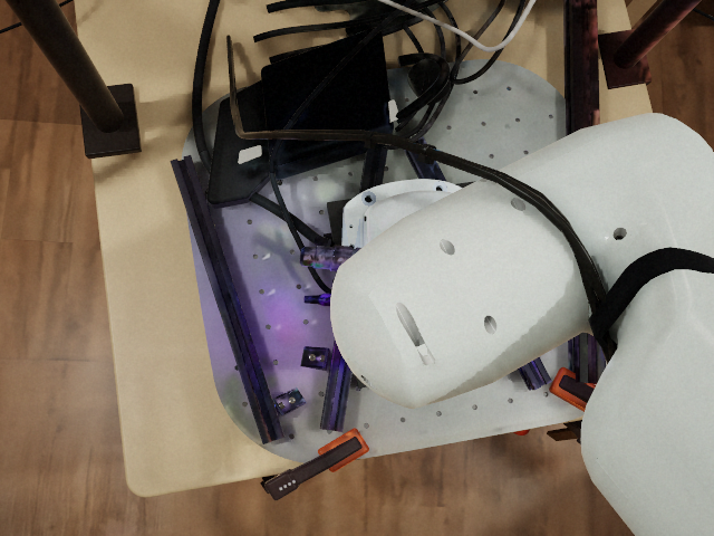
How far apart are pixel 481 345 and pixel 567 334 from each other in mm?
60

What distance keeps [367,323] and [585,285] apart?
0.389ft

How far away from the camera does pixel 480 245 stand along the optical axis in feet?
1.217

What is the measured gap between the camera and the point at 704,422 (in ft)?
0.963

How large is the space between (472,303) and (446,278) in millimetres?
18

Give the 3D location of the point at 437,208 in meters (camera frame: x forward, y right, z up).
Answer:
(0.398, 0.046, 0.034)

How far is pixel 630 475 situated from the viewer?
1.024ft

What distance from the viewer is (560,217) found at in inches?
14.49

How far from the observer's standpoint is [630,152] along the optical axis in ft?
1.292

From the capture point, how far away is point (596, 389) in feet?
1.131

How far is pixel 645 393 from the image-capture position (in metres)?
0.311

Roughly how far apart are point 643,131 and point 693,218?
66 millimetres

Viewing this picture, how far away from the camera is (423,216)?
1.299ft

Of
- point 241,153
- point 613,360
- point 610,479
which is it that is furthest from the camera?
point 241,153

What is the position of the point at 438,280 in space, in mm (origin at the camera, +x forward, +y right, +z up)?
(365, 43, -7)

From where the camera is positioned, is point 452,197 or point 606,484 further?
point 452,197

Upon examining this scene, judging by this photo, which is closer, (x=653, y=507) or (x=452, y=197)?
(x=653, y=507)

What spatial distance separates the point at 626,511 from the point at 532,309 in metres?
0.107

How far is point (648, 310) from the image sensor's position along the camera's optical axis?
1.107ft

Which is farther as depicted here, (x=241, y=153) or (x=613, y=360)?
(x=241, y=153)

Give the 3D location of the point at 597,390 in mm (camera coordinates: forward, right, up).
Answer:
(342, 117, -59)

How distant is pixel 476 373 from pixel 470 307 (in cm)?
4.1

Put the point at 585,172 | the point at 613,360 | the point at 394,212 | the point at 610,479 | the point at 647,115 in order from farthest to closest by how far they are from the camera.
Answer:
the point at 394,212 > the point at 647,115 > the point at 585,172 > the point at 613,360 > the point at 610,479
